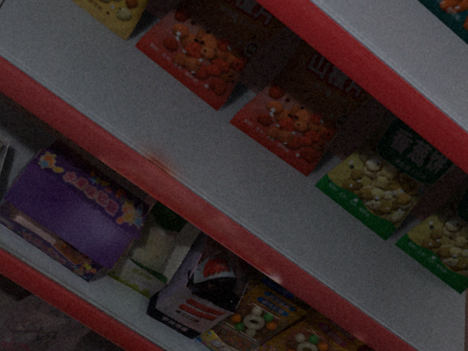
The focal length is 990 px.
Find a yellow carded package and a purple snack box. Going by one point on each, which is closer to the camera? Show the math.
Yellow carded package: at (310, 347), depth ≈ 174.5 cm
Purple snack box: at (85, 196), depth ≈ 157.1 cm
Comparison: 157.1 < 174.5
Closer to the camera: purple snack box
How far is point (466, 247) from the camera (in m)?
1.62
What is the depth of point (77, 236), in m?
1.60
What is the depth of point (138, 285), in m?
1.72
